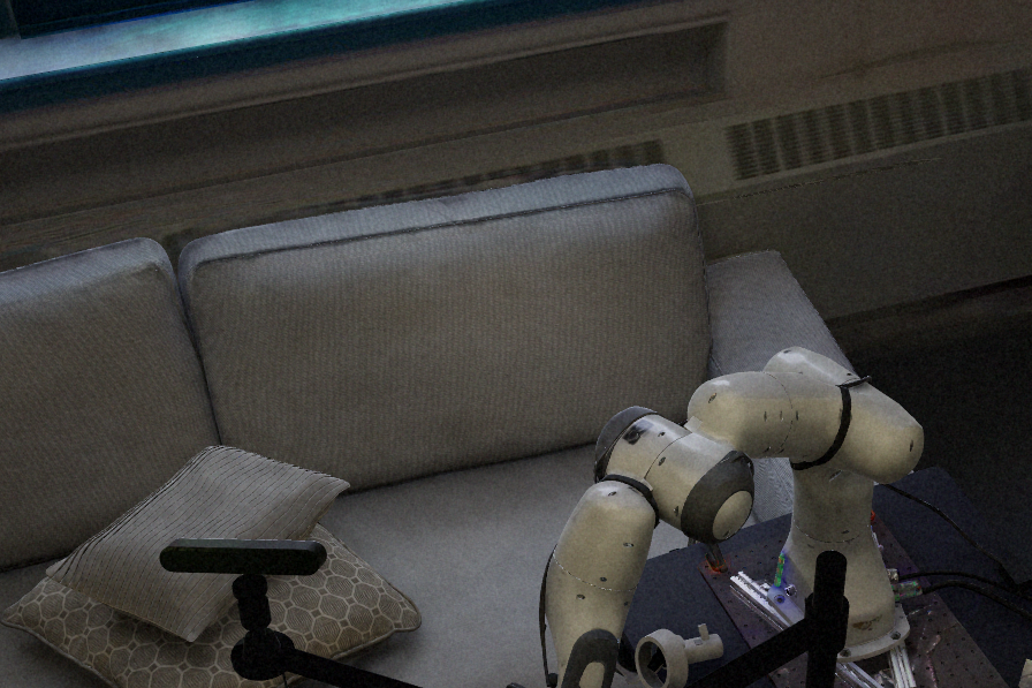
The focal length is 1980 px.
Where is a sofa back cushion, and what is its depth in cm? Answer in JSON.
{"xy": [537, 334], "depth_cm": 355.4}
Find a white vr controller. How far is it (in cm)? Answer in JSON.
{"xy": [689, 651], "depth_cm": 282.0}
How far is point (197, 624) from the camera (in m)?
3.00
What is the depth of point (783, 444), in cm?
249.6
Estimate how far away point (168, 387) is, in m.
3.41
